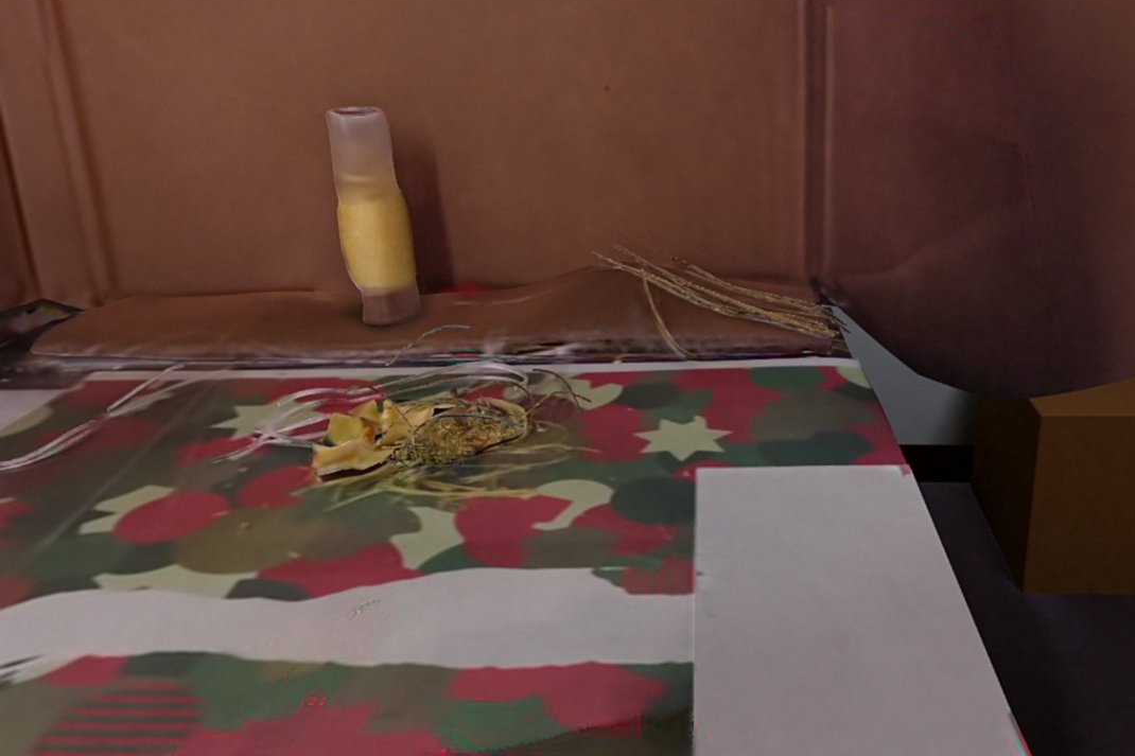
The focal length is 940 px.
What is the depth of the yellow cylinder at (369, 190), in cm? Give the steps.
Physical size: about 12.0 cm
Edges: (359, 106), (387, 324)
Apparent size = sqrt((387 - 359)^2 + (324 - 106)^2) = 220 px
Distance from the camera = focal length * physical size / apparent size = 940 * 12.0 / 220 = 51.3 cm
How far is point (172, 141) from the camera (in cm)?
57.1
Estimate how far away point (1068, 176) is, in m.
0.481
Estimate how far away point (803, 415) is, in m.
0.424
